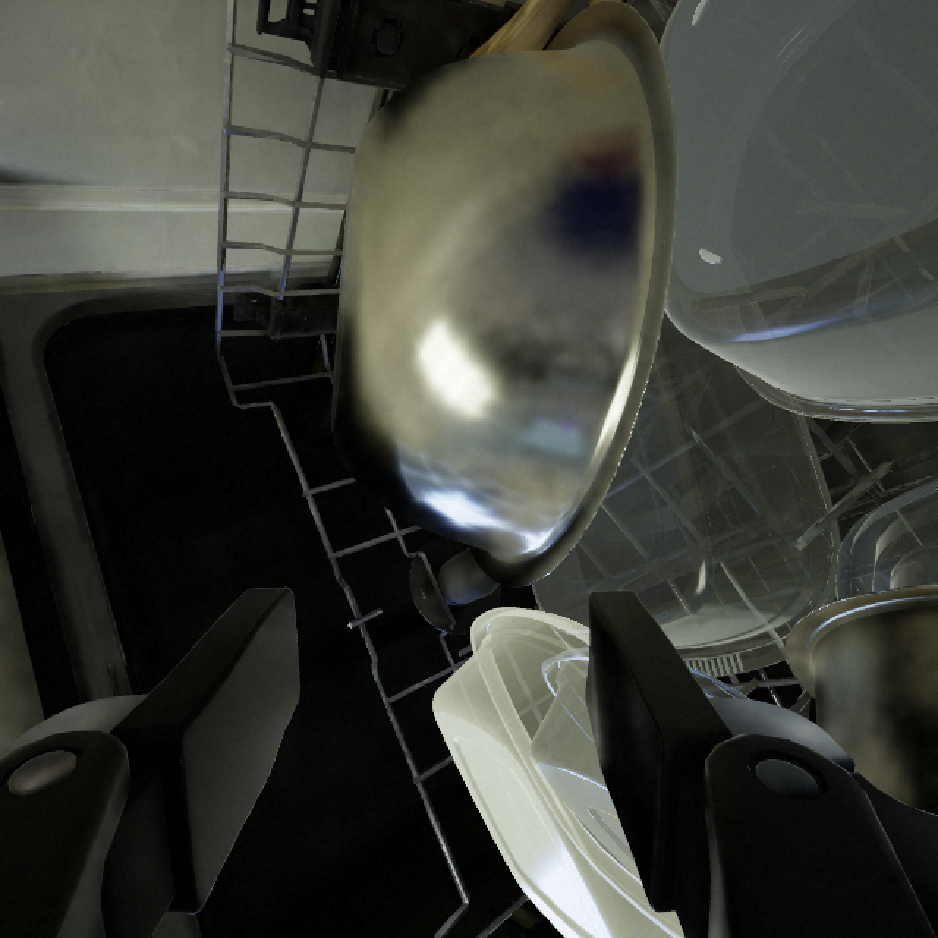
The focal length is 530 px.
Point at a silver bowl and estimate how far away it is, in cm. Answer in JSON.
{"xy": [563, 220], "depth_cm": 17.7}
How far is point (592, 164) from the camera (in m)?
0.180
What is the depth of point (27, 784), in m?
0.043
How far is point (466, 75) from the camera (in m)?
0.203
